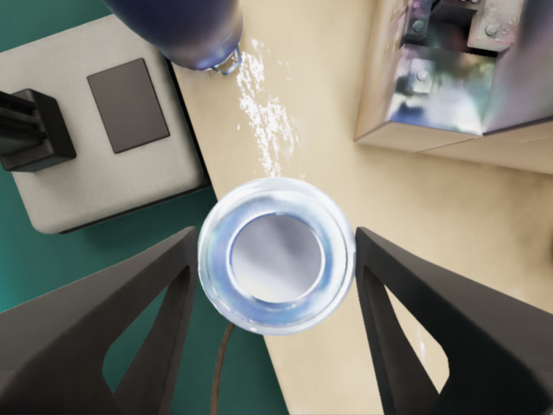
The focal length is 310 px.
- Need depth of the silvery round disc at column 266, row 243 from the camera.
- 11 centimeters
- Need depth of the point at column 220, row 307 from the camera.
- 11 centimeters
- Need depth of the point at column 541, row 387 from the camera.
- 4 centimeters
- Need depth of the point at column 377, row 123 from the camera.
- 18 centimeters
